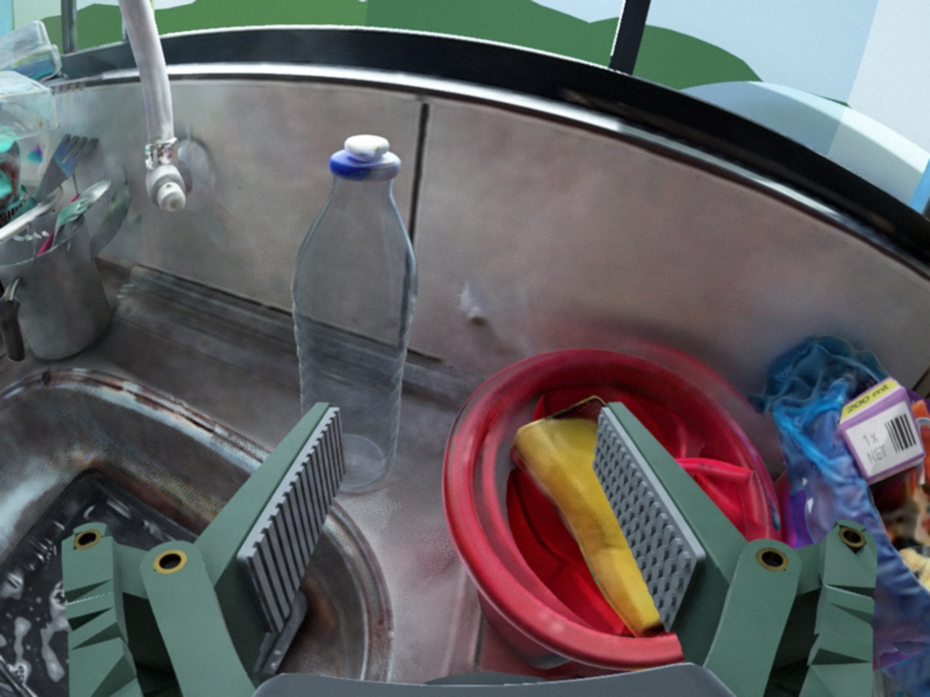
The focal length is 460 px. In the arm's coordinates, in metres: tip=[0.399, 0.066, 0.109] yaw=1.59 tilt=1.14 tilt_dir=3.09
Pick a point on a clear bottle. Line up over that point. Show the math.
Clear bottle: at (358, 237)
Spot straight below the gripper: (448, 511)
Gap right in the image ≈ -0.049 m
Gap up in the image ≈ 0.077 m
Image right, in the arm's axes = (cos(yaw), sin(yaw)) = (cos(1.59), sin(1.59)) = (-0.019, 1.000)
Image up, in the arm's axes = (-sin(yaw), cos(yaw)) = (-1.000, -0.019)
Move = gap right * image right + gap up * image up = -0.049 * (-0.019, 1.000) + 0.077 * (-1.000, -0.019) = (-0.076, -0.050) m
New position = tip + move = (0.399, 0.066) + (-0.076, -0.050) = (0.323, 0.016) m
Length of the move = sqrt((-0.076)^2 + (-0.050)^2) = 0.091 m
Lined up to begin with (within 0.02 m)? 0.091 >= 0.02, so no
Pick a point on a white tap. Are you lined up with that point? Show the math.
White tap: at (190, 159)
Spot straight below the gripper: (448, 511)
Gap right in the image ≈ -0.214 m
Gap up in the image ≈ 0.222 m
Image right, in the arm's axes = (cos(yaw), sin(yaw)) = (cos(1.59), sin(1.59)) = (-0.019, 1.000)
Image up, in the arm's axes = (-sin(yaw), cos(yaw)) = (-1.000, -0.019)
Move = gap right * image right + gap up * image up = -0.214 * (-0.019, 1.000) + 0.222 * (-1.000, -0.019) = (-0.218, -0.218) m
New position = tip + move = (0.399, 0.066) + (-0.218, -0.218) = (0.181, -0.152) m
Length of the move = sqrt((-0.218)^2 + (-0.218)^2) = 0.308 m
Lined up (within 0.02 m)? 0.308 >= 0.02, so no
